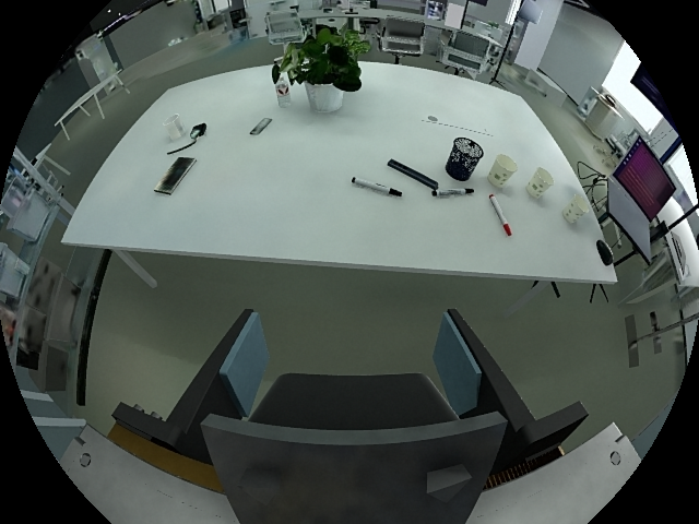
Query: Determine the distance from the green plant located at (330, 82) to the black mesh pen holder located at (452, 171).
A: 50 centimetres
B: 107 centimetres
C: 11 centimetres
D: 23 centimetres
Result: A
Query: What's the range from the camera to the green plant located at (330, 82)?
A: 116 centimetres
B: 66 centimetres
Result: B
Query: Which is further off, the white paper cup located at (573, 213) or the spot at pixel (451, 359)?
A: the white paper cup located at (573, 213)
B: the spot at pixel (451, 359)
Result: A
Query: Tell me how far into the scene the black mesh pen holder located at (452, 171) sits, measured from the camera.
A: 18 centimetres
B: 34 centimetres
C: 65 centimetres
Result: C
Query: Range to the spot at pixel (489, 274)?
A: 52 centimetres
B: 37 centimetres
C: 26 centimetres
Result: A
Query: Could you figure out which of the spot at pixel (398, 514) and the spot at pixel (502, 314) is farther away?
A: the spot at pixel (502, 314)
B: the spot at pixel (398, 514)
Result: A
